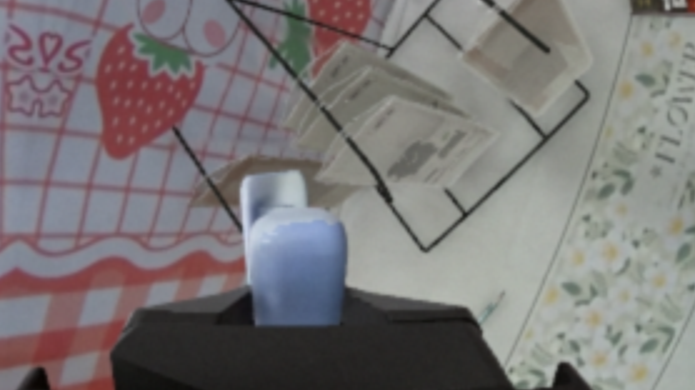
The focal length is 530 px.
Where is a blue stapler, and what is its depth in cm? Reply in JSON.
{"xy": [276, 241], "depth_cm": 13.0}
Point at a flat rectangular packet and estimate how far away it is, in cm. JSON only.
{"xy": [536, 13], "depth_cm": 29.6}
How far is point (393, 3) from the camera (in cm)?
62.0
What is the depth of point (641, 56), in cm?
43.2
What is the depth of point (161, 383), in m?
0.086
